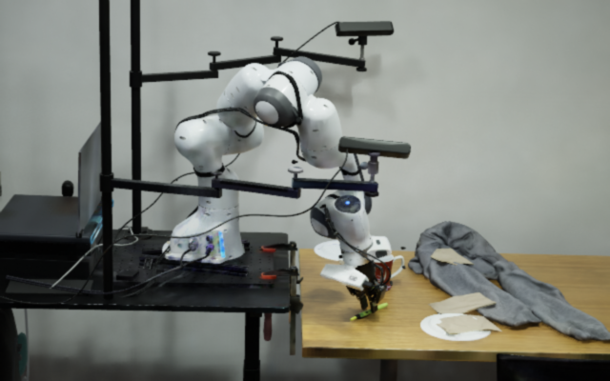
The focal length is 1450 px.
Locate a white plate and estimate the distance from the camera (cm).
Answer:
(426, 327), 384.9 cm

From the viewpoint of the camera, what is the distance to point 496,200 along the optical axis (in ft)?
14.896

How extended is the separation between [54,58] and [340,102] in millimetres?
875

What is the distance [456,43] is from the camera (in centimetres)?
439.0

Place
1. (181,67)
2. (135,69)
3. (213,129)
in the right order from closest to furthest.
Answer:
1. (213,129)
2. (135,69)
3. (181,67)

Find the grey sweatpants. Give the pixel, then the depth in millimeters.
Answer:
[534, 297], 4010 millimeters

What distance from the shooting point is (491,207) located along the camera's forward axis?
14.915 feet

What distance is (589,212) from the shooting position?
179.76 inches

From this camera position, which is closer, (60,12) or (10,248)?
(10,248)

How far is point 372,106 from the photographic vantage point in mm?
4435

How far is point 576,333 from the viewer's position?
12.449 feet

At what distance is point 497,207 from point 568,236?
0.253 metres

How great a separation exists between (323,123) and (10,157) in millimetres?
1259

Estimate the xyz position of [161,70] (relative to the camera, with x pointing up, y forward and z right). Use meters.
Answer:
(0.365, 4.374, -0.434)

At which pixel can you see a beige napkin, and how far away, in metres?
(451, 253), 4.264 metres

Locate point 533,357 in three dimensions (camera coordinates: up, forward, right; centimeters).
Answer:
(-42.0, 363.1, 57.3)

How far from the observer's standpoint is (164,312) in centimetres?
460.0

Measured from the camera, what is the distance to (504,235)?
457.5cm

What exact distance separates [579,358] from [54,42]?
71.15 inches

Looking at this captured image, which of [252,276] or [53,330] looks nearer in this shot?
[252,276]
